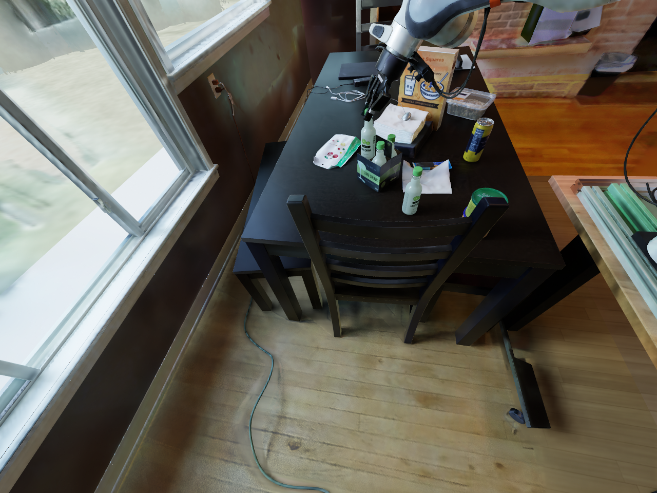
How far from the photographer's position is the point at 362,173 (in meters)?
0.936

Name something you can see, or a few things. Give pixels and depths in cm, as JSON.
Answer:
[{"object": "bottle", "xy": [370, 130], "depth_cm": 80.9}, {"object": "black chair", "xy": [410, 282], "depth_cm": 85.8}]

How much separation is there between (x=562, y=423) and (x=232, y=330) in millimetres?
1575

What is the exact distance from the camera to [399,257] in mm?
652

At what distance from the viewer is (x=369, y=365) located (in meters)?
1.263

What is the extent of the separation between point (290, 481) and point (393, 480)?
0.412 metres

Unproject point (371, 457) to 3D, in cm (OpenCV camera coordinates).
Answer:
(17.8, 86.6, 105.3)

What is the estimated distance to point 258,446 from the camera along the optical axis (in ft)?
3.654

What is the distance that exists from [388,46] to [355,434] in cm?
139.0

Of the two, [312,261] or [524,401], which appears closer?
[312,261]

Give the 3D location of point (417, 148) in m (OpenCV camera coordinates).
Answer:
(0.357, -0.391, 1.028)

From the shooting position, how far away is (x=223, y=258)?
1696mm

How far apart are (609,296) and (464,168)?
3.883 ft

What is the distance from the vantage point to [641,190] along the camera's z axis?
2.715 feet

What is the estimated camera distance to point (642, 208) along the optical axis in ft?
2.432

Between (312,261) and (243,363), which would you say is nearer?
(312,261)

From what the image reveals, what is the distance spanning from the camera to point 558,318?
1.312 meters

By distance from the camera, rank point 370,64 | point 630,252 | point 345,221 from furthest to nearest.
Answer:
point 370,64, point 630,252, point 345,221
